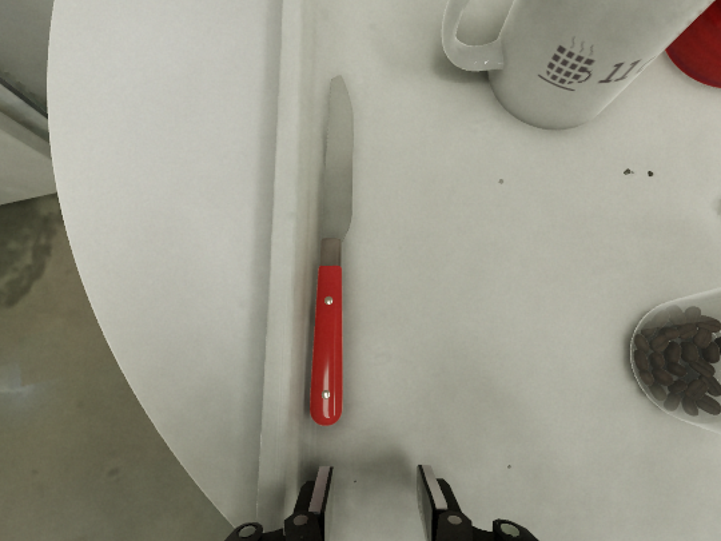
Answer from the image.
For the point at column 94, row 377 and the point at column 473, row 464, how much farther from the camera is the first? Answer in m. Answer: 0.719 metres
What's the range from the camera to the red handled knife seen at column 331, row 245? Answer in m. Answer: 0.203 metres
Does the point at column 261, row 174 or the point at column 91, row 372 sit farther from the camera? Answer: the point at column 91, row 372
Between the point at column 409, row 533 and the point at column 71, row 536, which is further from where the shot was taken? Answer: the point at column 71, row 536
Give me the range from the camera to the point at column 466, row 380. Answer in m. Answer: 0.194 metres
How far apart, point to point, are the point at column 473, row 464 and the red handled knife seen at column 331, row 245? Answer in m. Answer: 0.143 metres
